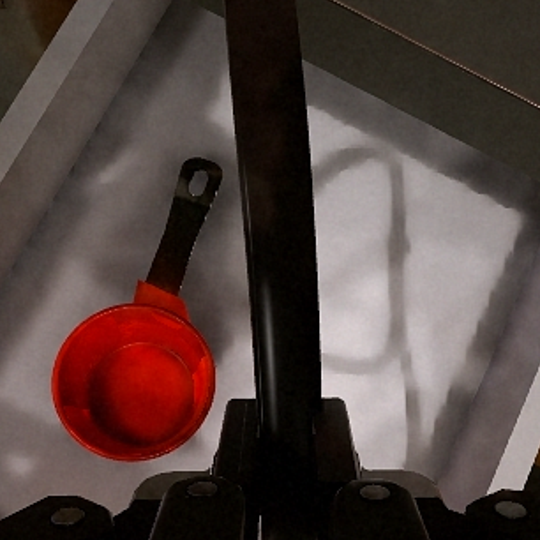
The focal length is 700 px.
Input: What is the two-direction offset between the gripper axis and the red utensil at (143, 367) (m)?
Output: left 0.062 meters, down 0.038 meters
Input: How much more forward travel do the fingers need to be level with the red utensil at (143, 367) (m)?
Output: 0.155 meters
